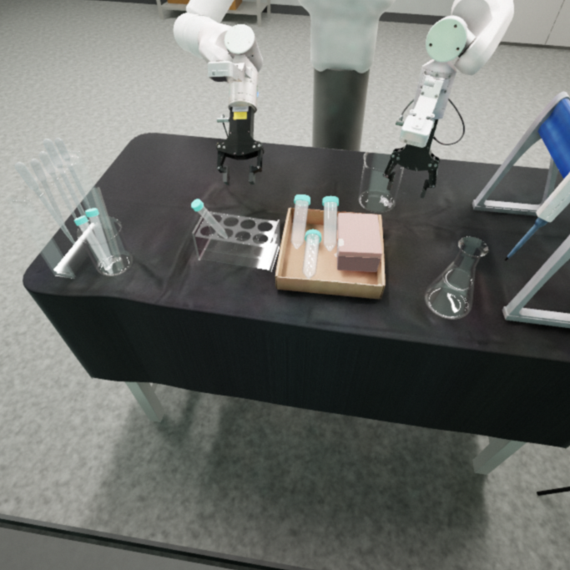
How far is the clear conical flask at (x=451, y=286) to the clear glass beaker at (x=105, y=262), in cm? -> 62.7 centimetres
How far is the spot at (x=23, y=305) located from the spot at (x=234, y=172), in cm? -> 121.4 centimetres
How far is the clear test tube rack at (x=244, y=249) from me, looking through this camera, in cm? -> 84.2 centimetres
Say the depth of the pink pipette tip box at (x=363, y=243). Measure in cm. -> 78.1 centimetres
